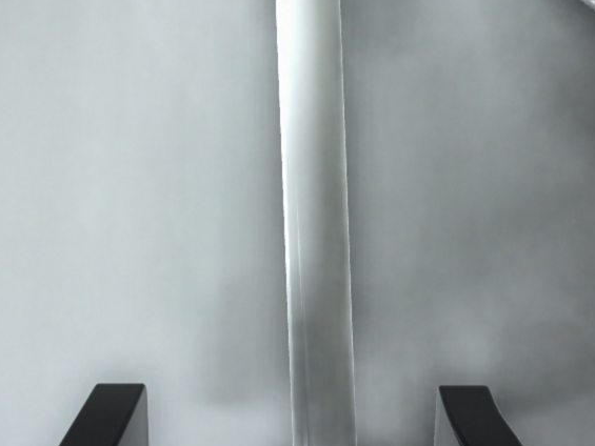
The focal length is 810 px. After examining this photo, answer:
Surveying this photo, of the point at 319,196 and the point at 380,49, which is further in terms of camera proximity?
the point at 380,49

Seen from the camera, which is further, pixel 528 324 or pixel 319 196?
pixel 528 324

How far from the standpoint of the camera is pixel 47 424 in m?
0.140

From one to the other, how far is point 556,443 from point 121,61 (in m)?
0.098

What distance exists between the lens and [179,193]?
0.443 ft

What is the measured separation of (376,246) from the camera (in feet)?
0.446

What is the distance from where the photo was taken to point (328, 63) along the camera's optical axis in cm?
11.1

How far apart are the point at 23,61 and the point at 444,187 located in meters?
0.073

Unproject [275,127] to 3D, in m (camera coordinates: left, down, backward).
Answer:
(0.004, -0.016, -0.134)

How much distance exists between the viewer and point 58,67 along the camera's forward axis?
0.435ft

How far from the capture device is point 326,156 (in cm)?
11.0

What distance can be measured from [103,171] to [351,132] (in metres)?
0.042

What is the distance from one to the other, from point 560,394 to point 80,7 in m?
0.103

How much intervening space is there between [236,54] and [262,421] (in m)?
0.063

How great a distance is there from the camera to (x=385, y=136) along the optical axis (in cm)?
13.4

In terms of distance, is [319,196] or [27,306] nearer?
[319,196]

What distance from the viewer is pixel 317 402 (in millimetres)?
111

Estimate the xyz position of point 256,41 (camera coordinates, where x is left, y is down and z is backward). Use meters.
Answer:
(0.007, -0.030, -0.132)

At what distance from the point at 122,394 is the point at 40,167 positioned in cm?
4.5

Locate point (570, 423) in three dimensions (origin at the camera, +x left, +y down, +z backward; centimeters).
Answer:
(-4.7, 3.4, -14.0)

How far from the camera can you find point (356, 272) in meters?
0.137
